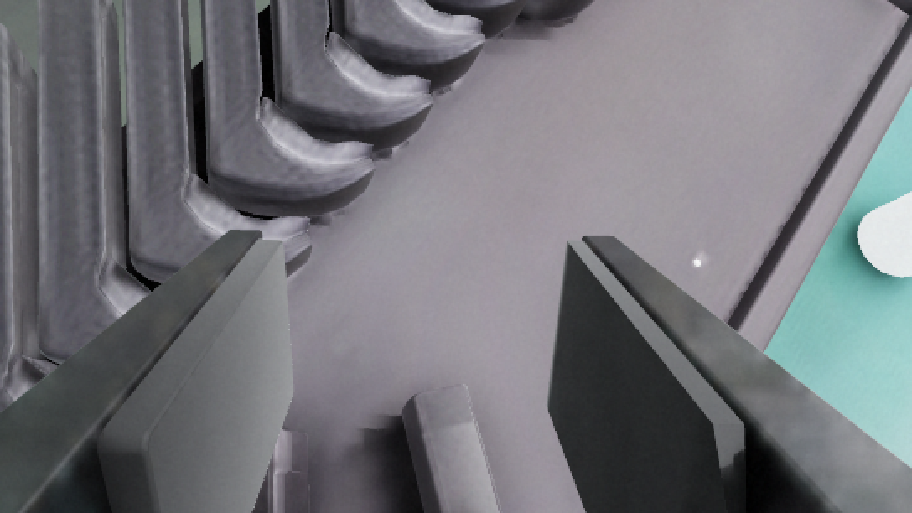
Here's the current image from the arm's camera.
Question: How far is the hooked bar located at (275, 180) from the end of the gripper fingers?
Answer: 7 cm

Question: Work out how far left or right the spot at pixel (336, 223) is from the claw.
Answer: 2 cm to the left

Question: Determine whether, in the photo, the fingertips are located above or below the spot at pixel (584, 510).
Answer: above

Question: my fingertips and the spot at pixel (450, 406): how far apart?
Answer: 5 cm

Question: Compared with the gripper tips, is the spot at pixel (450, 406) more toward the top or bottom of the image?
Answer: bottom

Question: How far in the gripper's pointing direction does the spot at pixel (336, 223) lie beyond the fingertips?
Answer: 8 cm

